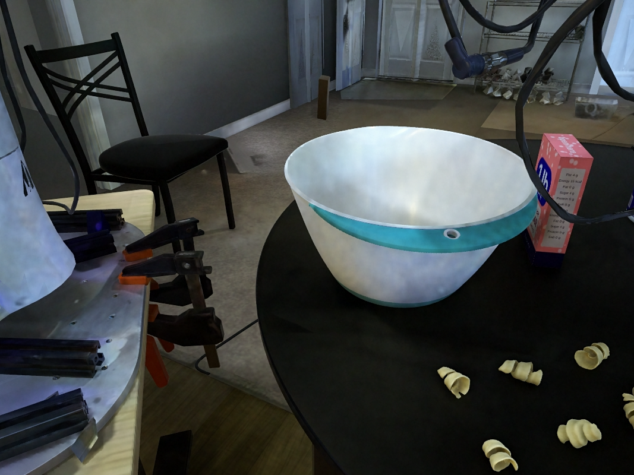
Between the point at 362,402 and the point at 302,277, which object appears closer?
the point at 362,402

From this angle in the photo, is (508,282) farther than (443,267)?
Yes

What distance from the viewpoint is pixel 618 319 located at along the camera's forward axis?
1.715ft

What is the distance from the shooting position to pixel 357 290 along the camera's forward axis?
52.5 cm

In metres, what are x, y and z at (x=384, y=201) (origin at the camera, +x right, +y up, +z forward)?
(0.101, 0.054, 0.673)

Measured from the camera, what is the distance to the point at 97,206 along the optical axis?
0.774m

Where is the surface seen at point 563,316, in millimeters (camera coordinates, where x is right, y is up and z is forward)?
(291, -93, 530)

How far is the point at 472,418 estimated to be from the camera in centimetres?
41.0

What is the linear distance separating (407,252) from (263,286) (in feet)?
0.762

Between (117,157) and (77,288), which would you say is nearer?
(77,288)

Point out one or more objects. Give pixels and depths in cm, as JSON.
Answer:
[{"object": "white mixing bowl", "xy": [396, 252], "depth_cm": 43.3}, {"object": "dry pasta", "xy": [584, 356], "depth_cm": 46.6}]

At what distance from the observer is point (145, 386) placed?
1.431m

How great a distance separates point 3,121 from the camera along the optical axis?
1.362ft

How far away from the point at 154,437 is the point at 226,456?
0.222 m

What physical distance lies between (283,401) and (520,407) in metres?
1.037

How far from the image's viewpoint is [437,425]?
40.5 cm

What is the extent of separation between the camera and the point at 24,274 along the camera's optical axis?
0.446 metres

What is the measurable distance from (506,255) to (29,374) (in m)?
0.599
